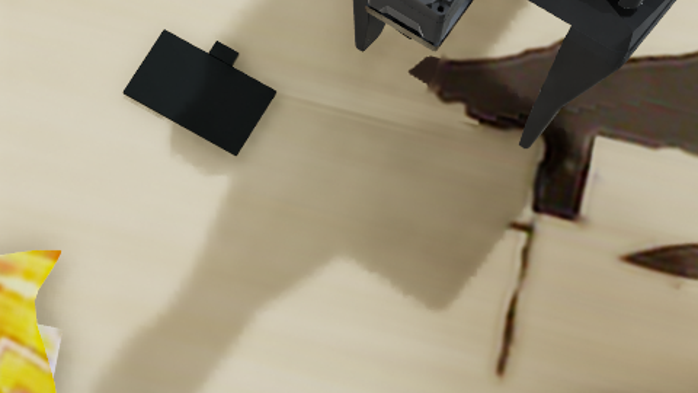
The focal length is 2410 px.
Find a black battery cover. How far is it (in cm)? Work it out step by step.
Position in the image: (169, 69)
Edges: (146, 54), (260, 117)
Size in pixels = √((260 - 146)² + (117 - 54)²) = 130 px
Actual size ≈ 4.9 cm
Depth = focal length × actual size / size in pixels = 2410 × 4.9 / 130 = 90.8 cm
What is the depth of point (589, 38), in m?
0.761
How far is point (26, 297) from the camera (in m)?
0.843
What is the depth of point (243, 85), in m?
0.885
